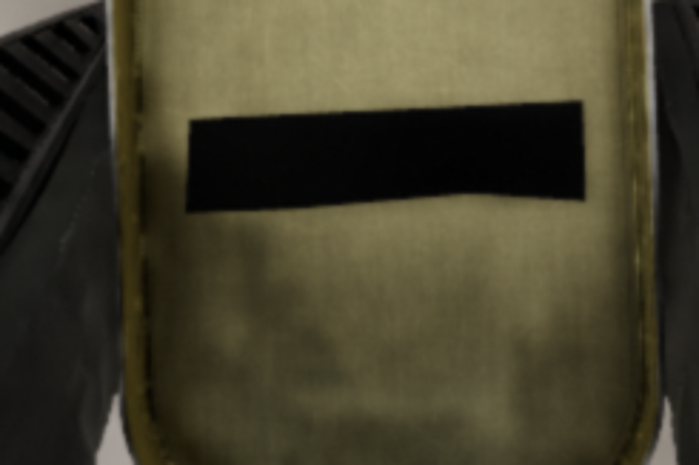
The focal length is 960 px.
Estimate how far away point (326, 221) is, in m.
0.101
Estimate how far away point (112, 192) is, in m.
0.098
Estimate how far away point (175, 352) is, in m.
0.102
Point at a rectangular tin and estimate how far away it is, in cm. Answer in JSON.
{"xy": [386, 377], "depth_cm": 10.0}
